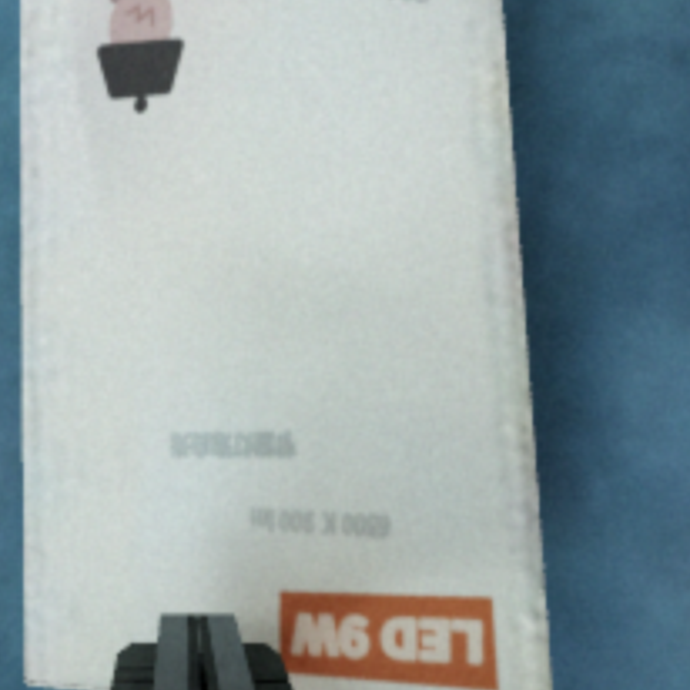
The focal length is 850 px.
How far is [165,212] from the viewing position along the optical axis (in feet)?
0.573

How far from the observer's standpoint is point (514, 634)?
0.176 m

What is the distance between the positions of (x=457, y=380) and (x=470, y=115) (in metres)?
0.051

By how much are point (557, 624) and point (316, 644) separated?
0.110 metres

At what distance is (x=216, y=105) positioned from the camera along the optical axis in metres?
0.173

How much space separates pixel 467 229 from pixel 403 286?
0.054 ft

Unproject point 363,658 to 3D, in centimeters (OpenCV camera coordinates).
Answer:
(0.1, 5.8, 17.8)

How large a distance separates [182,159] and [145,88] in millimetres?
18

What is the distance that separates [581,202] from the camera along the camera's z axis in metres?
0.260

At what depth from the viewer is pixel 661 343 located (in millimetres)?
262

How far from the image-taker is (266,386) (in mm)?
176

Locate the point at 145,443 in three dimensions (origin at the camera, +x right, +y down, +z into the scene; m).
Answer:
(-0.042, 0.020, 0.178)

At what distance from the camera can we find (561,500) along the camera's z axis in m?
0.266

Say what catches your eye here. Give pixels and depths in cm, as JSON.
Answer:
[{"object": "white box", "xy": [179, 453], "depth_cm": 17.7}]

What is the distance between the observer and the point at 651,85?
257 millimetres
